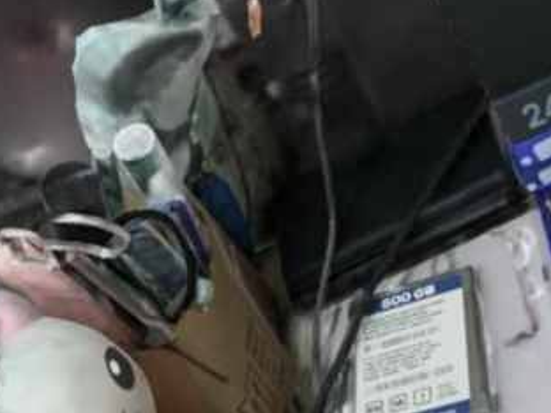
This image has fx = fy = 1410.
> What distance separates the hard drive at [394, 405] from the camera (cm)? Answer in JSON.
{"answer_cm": 68.0}
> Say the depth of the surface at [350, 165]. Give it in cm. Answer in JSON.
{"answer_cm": 78.9}
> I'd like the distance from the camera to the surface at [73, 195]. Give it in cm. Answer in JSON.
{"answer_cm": 63.6}
